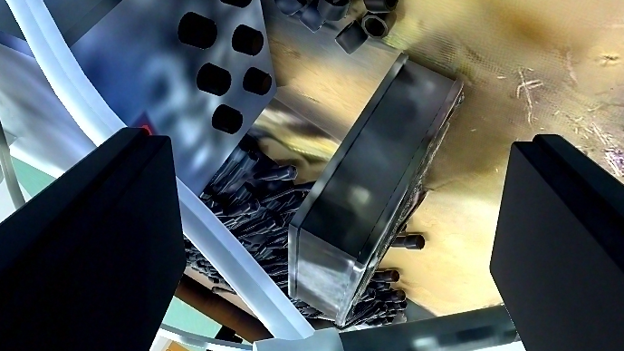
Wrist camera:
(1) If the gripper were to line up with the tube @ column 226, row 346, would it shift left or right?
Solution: left
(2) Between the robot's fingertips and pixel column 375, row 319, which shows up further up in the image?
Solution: the robot's fingertips
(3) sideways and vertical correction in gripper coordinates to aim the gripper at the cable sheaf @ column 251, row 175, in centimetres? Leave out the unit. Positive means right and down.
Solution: (-7.2, 15.4)
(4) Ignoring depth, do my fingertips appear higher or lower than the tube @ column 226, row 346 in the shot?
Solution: higher
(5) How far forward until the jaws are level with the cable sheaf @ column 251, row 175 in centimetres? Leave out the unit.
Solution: 32.7
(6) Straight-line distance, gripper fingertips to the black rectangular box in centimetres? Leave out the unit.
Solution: 14.7
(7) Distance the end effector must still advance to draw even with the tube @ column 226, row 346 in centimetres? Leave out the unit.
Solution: 6.6
